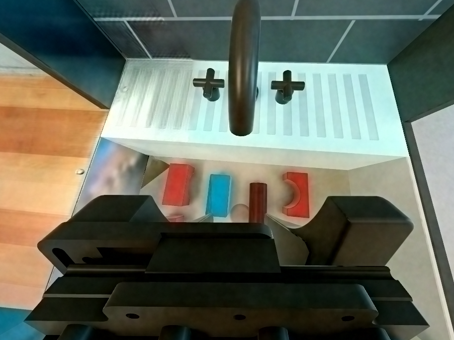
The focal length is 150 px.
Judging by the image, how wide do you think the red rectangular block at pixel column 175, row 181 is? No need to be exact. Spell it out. Three centimetres.
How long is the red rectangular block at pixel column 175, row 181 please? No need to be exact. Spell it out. Six centimetres.
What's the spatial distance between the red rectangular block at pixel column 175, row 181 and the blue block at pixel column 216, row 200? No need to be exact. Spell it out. Seven centimetres.
